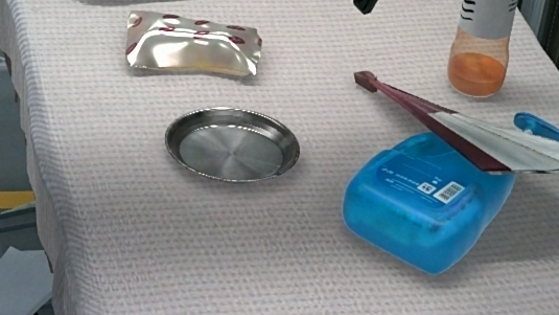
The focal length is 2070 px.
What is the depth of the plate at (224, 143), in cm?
221.0
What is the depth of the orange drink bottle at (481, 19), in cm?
233.3
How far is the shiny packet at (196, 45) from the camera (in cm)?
233.3
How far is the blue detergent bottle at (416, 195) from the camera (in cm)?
208.5
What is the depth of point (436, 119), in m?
2.219
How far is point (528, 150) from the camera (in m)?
2.145
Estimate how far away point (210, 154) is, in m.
2.184
